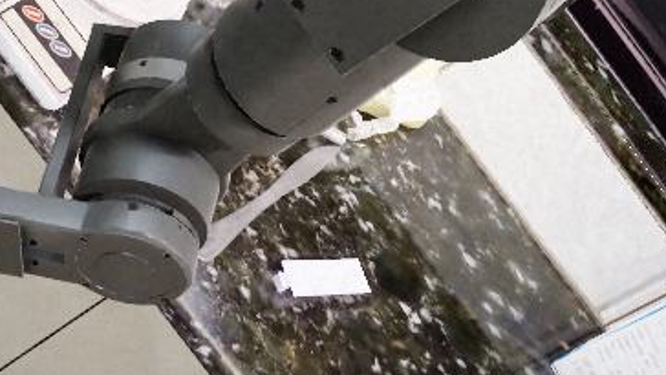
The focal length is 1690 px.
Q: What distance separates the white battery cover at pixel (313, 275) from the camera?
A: 1.28m
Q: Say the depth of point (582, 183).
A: 1.49m
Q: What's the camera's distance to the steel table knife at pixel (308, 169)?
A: 1.34m
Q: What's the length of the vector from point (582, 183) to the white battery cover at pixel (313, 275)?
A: 0.32m
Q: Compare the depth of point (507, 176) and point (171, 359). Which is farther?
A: point (171, 359)
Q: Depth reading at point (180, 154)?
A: 0.82m
